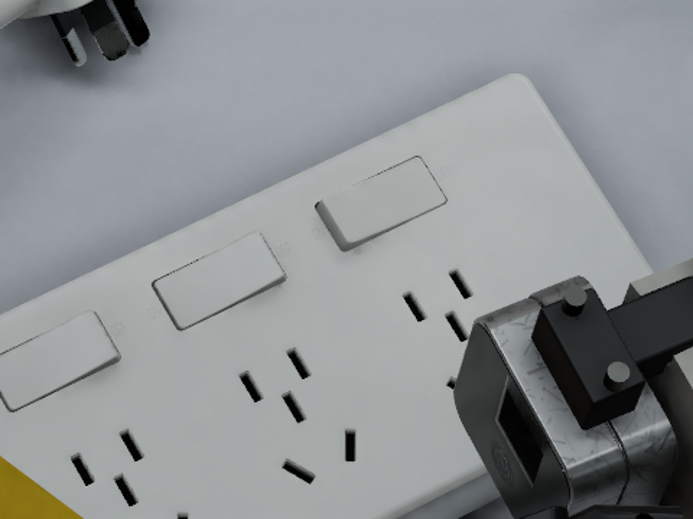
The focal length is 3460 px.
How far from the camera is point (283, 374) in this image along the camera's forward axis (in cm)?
79.6

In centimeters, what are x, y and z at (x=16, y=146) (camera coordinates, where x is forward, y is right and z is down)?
(84.1, -8.0, -2.8)

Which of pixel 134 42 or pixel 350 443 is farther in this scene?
pixel 134 42

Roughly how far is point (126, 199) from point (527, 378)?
8.47 inches

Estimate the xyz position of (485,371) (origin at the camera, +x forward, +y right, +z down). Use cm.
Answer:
(65.9, 2.7, 2.1)

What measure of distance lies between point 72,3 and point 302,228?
3.05 inches

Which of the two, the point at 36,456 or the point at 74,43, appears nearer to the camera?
the point at 36,456

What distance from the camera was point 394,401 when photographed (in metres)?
0.80

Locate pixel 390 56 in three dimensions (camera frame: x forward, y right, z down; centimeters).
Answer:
(86.2, 1.1, -5.1)

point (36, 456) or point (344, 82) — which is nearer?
point (36, 456)

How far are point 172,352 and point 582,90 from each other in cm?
13.6

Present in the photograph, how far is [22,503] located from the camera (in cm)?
56.3

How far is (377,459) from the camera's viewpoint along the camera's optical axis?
0.79 meters

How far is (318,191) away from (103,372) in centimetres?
6.9

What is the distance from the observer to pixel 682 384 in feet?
2.10

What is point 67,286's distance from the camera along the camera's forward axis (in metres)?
0.80

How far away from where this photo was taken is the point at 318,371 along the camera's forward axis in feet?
2.62

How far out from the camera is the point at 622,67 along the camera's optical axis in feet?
2.85

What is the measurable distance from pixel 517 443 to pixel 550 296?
0.04m

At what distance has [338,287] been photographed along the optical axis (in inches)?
31.75
